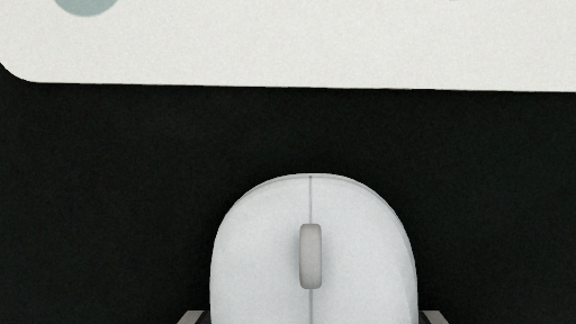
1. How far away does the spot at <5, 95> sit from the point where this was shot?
12.5 cm
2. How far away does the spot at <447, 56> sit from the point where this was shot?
11.0 cm
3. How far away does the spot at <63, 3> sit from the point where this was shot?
11.9 cm
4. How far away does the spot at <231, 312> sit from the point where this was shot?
9.4 cm
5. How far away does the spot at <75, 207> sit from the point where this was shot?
12.4 cm
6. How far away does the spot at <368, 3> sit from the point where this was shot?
11.1 cm
